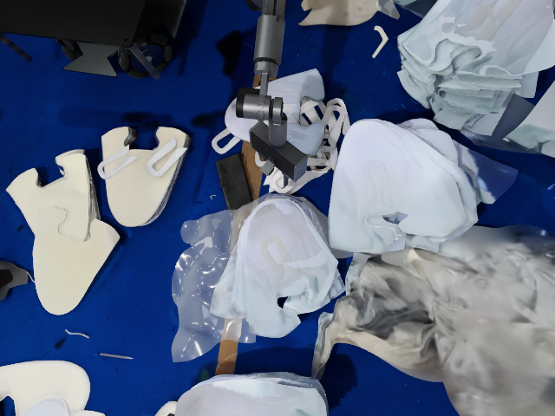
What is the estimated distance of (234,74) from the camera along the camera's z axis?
1.39 meters

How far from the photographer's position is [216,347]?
3.933 feet

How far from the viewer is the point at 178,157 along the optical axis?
1302 millimetres

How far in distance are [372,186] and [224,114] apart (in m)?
0.55

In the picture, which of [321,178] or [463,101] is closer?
[463,101]

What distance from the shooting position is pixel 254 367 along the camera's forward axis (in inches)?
46.00

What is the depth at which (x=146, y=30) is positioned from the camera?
1294mm

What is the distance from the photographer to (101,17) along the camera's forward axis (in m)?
1.13

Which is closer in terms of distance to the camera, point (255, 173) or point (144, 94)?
point (255, 173)

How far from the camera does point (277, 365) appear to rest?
116.0 centimetres

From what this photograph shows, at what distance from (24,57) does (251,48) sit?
2.388 feet

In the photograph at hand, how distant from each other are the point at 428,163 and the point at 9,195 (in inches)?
52.85

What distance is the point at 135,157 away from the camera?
1.32m

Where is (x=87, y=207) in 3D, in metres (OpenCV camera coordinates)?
(-0.592, -0.001, 1.312)

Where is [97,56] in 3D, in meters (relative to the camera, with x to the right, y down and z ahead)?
(-0.569, -0.478, 1.333)

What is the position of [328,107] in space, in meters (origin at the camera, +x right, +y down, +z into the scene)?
(0.156, -0.310, 1.295)

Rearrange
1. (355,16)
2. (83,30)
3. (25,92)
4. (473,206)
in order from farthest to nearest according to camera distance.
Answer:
1. (25,92)
2. (355,16)
3. (83,30)
4. (473,206)

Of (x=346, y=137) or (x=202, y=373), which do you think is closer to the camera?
(x=346, y=137)

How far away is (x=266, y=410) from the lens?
946 millimetres

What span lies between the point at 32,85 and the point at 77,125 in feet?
0.86

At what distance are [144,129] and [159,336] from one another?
666 millimetres

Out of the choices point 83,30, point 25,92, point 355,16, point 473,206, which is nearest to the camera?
point 473,206

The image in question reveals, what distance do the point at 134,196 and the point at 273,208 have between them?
1.483 feet
